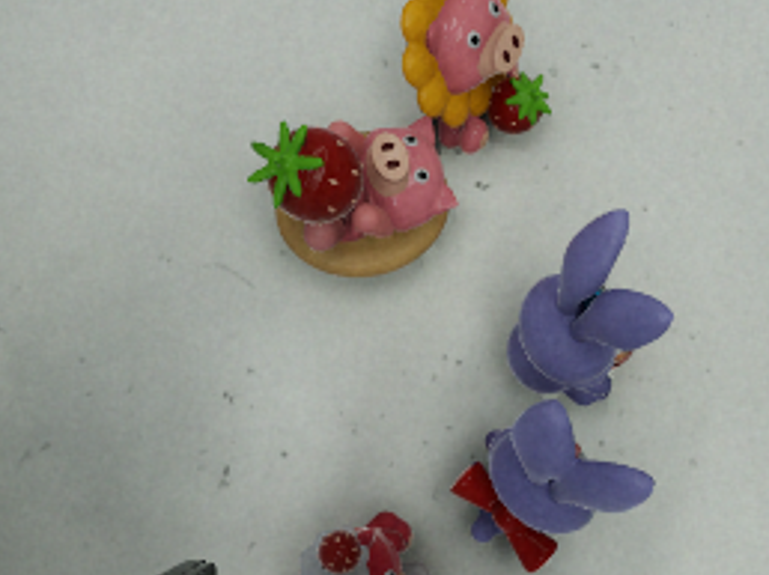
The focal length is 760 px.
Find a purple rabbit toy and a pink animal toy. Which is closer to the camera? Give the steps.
Purple rabbit toy: at (535, 475), depth ≈ 21.0 cm
Pink animal toy: at (371, 201), depth ≈ 26.0 cm
Compare the depths: 21.0 < 26.0
Closer to the camera: purple rabbit toy
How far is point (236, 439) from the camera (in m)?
0.269
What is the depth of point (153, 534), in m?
0.262
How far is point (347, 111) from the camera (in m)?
0.293
